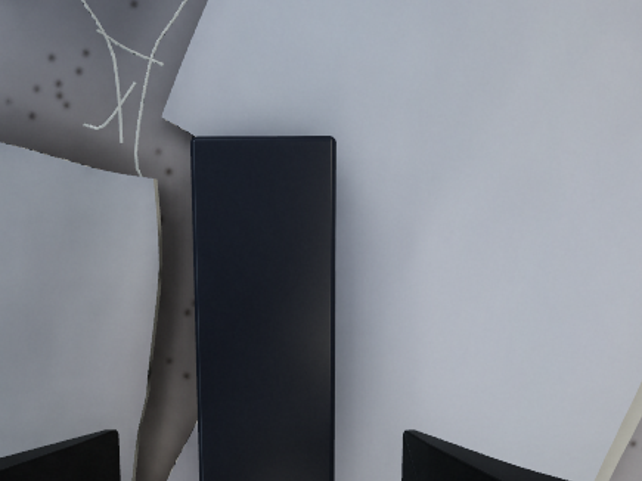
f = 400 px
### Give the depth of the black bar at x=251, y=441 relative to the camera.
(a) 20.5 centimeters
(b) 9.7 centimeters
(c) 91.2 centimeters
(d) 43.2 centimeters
(b) 9.7 centimeters

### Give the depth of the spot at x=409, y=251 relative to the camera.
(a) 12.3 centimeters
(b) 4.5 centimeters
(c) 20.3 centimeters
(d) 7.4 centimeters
(a) 12.3 centimeters

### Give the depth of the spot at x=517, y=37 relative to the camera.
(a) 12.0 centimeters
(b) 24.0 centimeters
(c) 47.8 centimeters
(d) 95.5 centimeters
(a) 12.0 centimeters

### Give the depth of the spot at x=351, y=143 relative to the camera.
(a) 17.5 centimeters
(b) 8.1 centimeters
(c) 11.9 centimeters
(c) 11.9 centimeters

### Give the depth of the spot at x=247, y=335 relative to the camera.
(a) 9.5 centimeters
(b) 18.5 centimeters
(a) 9.5 centimeters

